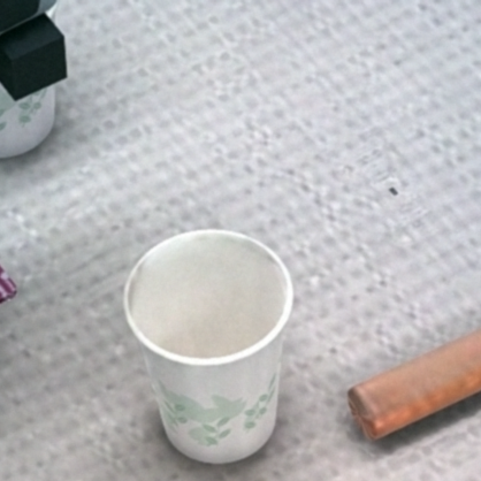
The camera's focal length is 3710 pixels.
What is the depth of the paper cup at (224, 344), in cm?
168.3
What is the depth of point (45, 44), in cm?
151.8
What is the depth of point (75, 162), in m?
1.744
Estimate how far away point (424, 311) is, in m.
1.680
